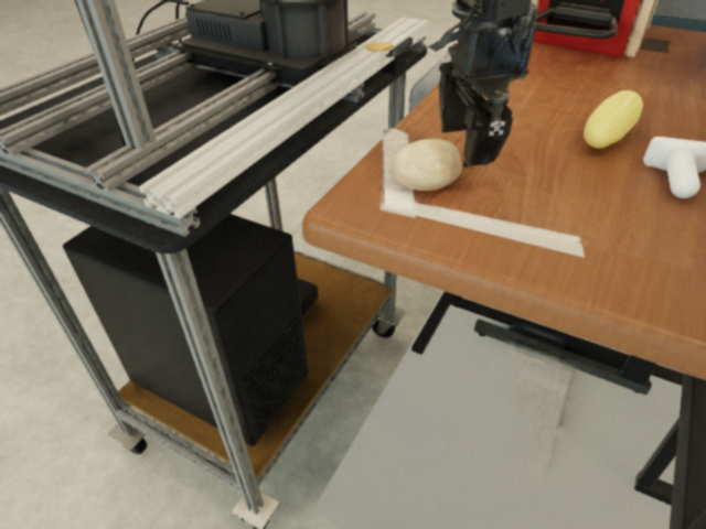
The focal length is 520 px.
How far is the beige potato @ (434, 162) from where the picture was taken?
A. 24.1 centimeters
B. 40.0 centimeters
B

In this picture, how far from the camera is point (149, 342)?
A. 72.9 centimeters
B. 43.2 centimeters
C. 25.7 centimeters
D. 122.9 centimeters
A

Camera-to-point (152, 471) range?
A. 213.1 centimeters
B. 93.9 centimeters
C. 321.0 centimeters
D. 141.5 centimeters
B

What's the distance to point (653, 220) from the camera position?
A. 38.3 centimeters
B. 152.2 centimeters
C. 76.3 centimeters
A

